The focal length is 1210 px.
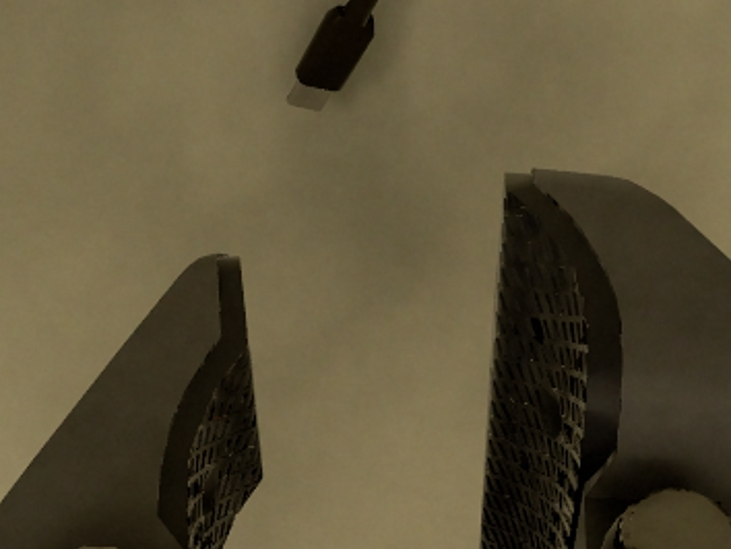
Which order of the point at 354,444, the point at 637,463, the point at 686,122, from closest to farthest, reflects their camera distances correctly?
the point at 637,463 < the point at 686,122 < the point at 354,444

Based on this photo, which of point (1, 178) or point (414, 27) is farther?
point (1, 178)

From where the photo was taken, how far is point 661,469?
8.9cm

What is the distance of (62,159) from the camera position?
0.774 ft

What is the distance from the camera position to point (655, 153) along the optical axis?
0.786ft

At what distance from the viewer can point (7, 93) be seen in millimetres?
221

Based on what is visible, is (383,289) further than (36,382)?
No

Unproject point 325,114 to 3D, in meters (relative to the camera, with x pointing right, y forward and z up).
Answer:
(-0.008, 0.228, 0.030)

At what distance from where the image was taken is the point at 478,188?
247mm

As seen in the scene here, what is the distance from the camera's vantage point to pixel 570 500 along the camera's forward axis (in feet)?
0.319

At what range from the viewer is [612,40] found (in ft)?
0.703

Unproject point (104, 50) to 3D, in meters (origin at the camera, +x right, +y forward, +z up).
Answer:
(-0.046, 0.213, 0.040)

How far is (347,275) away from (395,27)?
75 millimetres

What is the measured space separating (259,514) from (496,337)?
272 millimetres

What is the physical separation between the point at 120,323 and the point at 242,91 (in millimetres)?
84

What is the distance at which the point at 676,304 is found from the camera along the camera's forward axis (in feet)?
0.296
